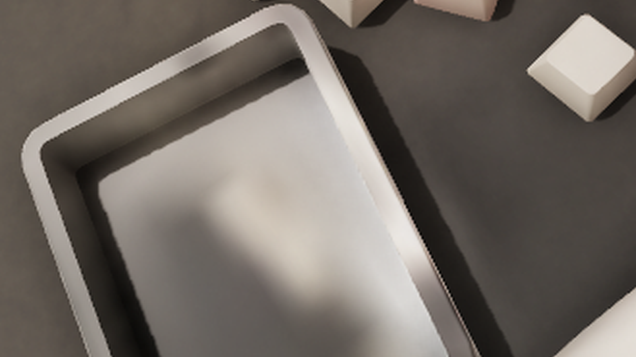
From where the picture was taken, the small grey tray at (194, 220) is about 27.4 centimeters away.
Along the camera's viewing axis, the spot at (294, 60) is 28.0 centimeters out.
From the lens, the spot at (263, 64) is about 27.7 centimeters away.
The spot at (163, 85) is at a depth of 26.6 centimeters.
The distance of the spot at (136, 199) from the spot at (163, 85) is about 3.0 centimeters.
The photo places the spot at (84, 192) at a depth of 28.2 centimeters.
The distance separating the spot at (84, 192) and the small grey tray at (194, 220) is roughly 3.0 centimeters.
